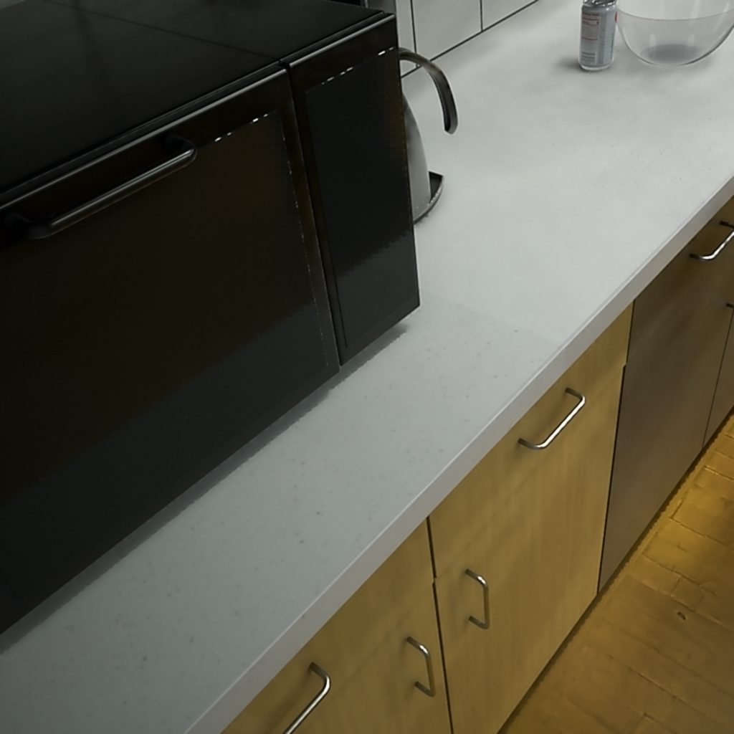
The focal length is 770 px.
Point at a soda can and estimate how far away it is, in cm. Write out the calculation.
Position in the image: (601, 16)
Edges: (579, 33), (614, 35)
Apparent size = sqrt((614 - 579)^2 + (35 - 33)^2) = 35 px
True size ≈ 5.6 cm
Distance from the camera = focal length * true size / apparent size = 770 * 5.6 / 35 = 123.2 cm
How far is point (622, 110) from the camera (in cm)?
118.4
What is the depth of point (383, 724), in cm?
87.9
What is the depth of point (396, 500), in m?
0.669
